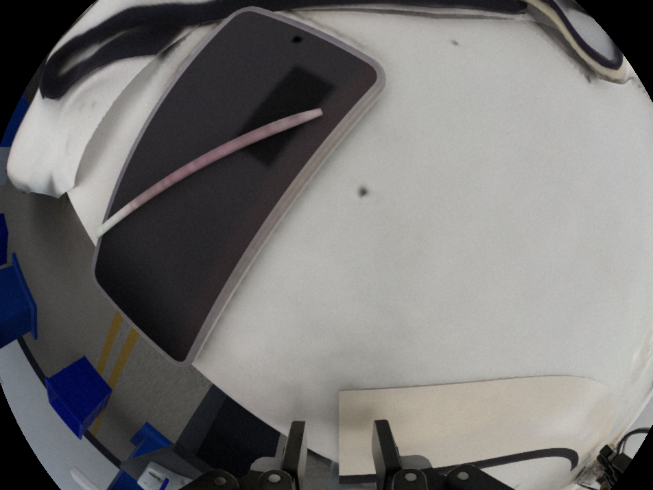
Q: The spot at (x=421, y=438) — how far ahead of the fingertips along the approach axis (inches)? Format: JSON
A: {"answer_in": 0.6}
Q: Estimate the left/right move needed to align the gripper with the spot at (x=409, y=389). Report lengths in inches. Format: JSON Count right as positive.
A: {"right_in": 1.4}
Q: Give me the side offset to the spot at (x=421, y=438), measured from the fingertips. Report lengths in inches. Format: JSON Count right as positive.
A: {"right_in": 2.0}
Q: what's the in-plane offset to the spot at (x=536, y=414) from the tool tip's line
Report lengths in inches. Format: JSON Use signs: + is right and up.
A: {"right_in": 6.2, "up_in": -1.3}
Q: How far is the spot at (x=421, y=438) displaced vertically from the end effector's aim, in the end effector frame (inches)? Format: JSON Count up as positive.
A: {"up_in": -0.8}
